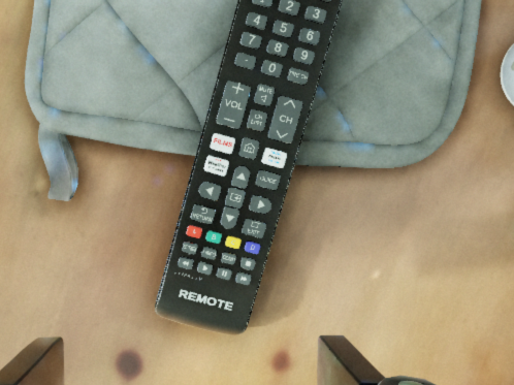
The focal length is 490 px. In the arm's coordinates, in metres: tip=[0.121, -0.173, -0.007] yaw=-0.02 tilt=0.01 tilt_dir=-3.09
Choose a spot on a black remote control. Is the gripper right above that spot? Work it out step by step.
Black remote control: pixel (253, 115)
Where the gripper would land: (196, 307)
Error right in the picture: about 0.025 m
Error up in the picture: about 0.087 m
Picture right, in the arm's axes = (cos(yaw), sin(yaw)) = (cos(-0.02), sin(-0.02)) = (1.000, -0.020)
Picture up, in the arm's axes = (-sin(yaw), cos(yaw)) = (0.020, 1.000)
Move = error right * picture right + error up * picture up = 0.025 * (1.000, -0.020) + 0.087 * (0.020, 1.000) = (0.027, 0.086) m
Target = tip + move = (0.121, -0.173) + (0.027, 0.086) = (0.148, -0.087) m
Distance to move = sqrt(0.027^2 + 0.086^2) = 0.090 m
Lined up (within 0.02 m)? 0.090 >= 0.02, so no
